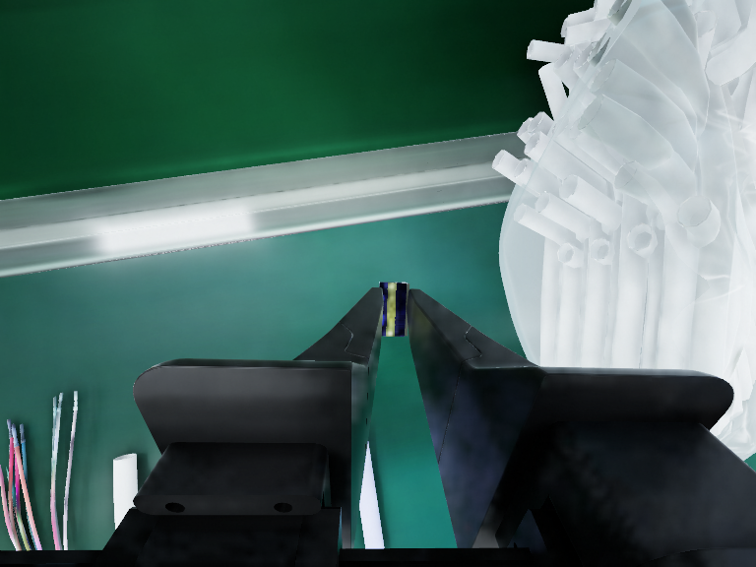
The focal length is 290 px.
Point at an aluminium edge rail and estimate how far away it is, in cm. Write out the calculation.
Pixel: (328, 182)
Opposite edges: (258, 166), (268, 238)
Size in pixels = √((268 - 258)² + (238 - 166)²) = 73 px
Real size ≈ 4.8 cm
Distance from the camera = focal length × real size / size in pixels = 290 × 4.8 / 73 = 19.1 cm
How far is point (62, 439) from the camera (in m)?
0.174
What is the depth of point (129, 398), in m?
0.178
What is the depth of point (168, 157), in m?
0.196
